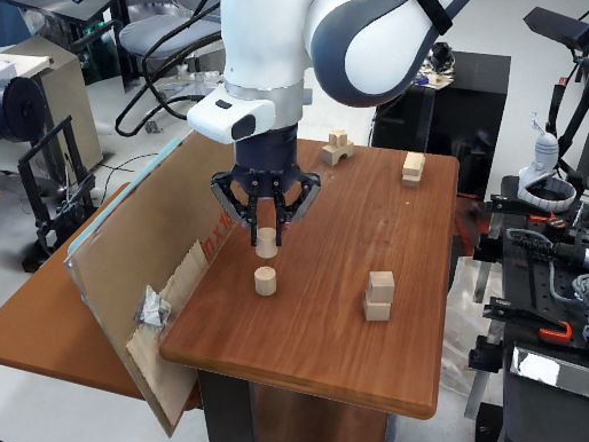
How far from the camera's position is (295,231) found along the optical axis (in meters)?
0.90

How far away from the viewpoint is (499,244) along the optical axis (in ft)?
3.21

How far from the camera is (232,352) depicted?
0.70 m

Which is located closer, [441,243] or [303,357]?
[303,357]

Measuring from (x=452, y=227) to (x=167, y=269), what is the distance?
457 mm

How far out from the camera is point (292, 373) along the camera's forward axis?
67.0 centimetres

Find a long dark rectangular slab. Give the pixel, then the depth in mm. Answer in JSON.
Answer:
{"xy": [546, 369], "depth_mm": 684}

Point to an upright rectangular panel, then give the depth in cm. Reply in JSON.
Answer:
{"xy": [118, 273], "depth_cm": 68.3}

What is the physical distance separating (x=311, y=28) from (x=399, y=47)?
0.10 m

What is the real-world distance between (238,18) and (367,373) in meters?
0.42

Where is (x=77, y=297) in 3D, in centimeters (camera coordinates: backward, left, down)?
(-98.3, 38.3, 13.5)

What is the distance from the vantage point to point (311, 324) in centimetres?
73.4

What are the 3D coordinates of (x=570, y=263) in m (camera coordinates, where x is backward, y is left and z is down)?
(-0.826, -0.407, 0.063)

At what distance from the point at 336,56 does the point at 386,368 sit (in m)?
0.38

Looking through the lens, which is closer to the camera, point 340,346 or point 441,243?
point 340,346

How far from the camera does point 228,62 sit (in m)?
0.58

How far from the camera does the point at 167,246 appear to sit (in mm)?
780

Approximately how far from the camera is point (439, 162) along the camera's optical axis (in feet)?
3.52

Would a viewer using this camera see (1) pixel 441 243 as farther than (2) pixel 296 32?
Yes
